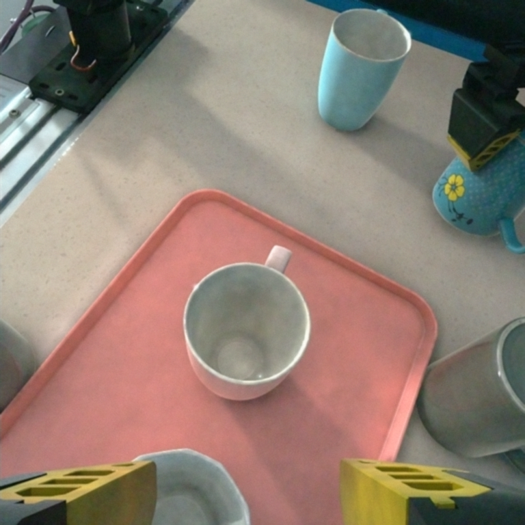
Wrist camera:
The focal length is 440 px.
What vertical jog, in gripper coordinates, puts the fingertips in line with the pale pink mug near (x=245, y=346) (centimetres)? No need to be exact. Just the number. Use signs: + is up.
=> -2
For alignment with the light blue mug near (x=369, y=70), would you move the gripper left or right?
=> right
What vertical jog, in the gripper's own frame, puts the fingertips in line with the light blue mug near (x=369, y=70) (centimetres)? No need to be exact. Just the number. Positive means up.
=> +24
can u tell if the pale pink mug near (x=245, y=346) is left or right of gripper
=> left
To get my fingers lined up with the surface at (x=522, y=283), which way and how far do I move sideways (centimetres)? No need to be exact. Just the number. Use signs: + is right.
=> +27
